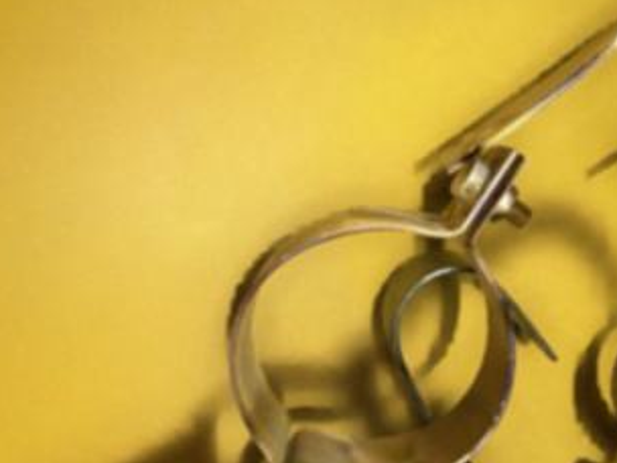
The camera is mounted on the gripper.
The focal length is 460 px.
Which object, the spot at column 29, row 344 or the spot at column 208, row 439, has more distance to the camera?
It would be the spot at column 208, row 439.
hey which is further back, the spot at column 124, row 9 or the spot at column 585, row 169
My answer is the spot at column 585, row 169.
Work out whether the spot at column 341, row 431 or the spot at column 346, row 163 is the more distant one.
I'd go with the spot at column 341, row 431.
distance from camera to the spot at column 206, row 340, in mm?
The camera is 136 millimetres from the spot at column 206, row 340.
